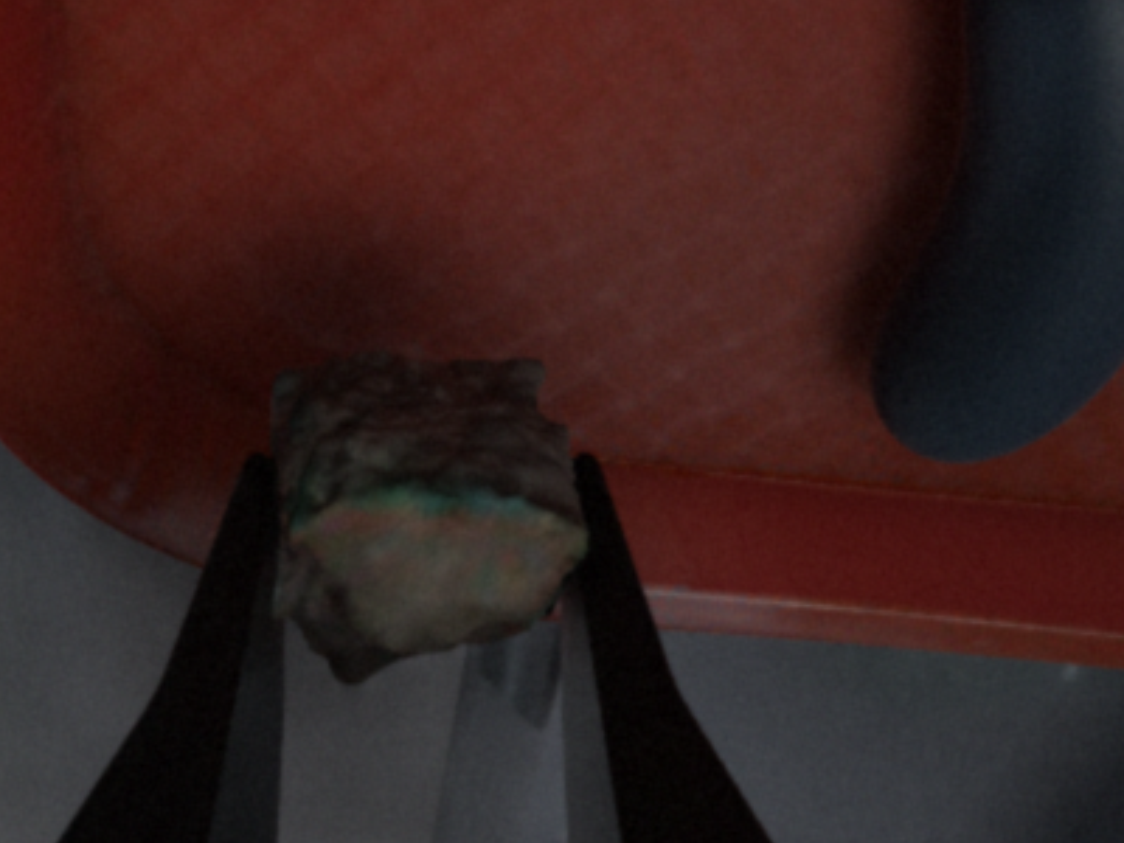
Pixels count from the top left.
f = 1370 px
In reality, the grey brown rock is 3 centimetres wide.
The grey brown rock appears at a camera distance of 12 centimetres.
